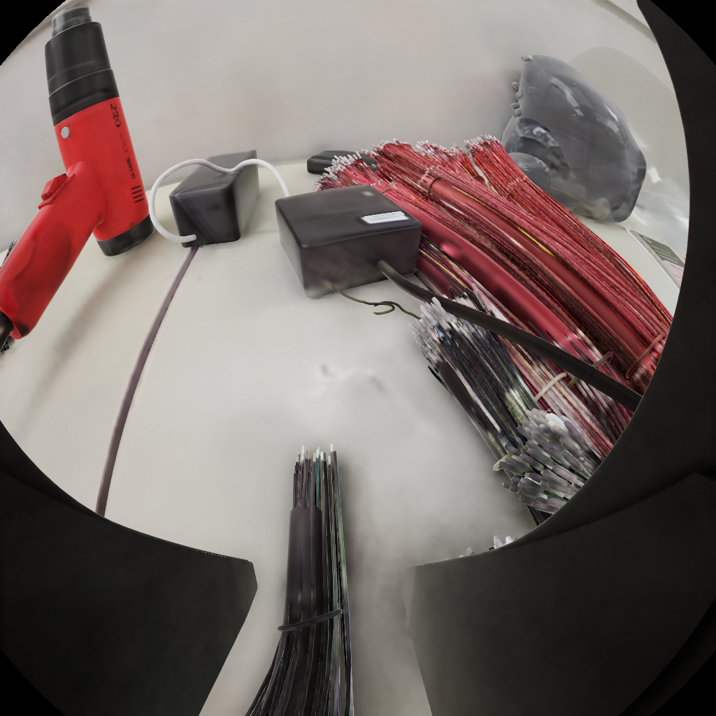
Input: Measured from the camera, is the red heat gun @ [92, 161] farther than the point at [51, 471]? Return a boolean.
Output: True
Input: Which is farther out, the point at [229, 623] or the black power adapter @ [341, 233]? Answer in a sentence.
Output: From the camera's viewpoint, the farther of the point at [229, 623] and the black power adapter @ [341, 233] is the black power adapter @ [341, 233].
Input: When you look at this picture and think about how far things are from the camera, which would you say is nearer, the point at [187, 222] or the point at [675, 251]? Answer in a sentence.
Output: Comparing how far the point at [187, 222] and the point at [675, 251] are from the camera, the nearer is the point at [187, 222].
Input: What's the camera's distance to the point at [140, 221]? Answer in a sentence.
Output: Looking through the camera, the point at [140, 221] is about 8.9 in away.
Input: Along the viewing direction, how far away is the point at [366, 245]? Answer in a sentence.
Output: Relative to the camera, the point at [366, 245] sits at a depth of 6.5 in.
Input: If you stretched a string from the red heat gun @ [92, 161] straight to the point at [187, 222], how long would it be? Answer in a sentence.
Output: The direct distance between the red heat gun @ [92, 161] and the point at [187, 222] works out to 4.3 in.
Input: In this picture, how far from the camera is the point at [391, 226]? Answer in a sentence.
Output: The point at [391, 226] has a depth from the camera of 6.6 in.
